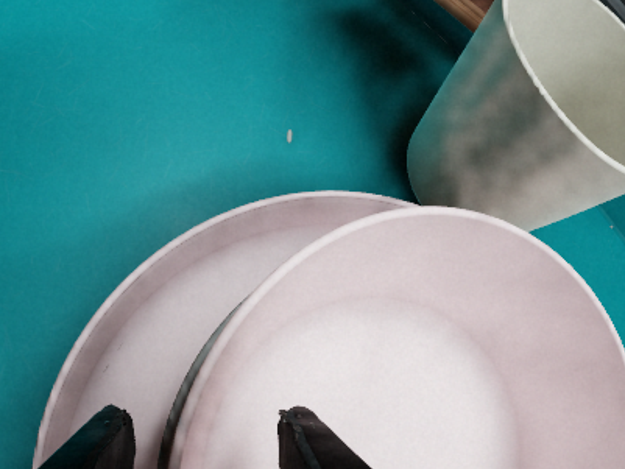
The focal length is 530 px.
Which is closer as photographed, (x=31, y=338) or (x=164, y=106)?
(x=31, y=338)

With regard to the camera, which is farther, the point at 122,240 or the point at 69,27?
the point at 69,27

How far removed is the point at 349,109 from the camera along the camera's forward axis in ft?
0.69

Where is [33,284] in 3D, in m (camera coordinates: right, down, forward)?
(-0.085, 0.016, 0.147)

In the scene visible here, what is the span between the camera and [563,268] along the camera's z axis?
12.3cm

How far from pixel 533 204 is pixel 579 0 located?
7.6 cm

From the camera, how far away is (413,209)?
11.1cm

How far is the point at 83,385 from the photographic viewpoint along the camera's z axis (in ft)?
0.43

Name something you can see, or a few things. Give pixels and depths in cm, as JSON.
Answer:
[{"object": "cream cup", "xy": [554, 53], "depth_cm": 18.2}]

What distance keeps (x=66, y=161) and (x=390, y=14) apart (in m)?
0.17

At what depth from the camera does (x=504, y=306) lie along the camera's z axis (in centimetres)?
14.0

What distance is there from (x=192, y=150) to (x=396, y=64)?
0.10 m

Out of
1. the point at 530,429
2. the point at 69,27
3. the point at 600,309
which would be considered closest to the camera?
the point at 600,309

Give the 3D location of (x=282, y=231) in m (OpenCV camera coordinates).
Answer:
(-0.010, -0.001, 0.172)

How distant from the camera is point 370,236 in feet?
0.37

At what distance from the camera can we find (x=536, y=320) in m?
0.14

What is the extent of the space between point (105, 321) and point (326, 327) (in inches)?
2.35

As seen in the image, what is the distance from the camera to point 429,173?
18.6cm
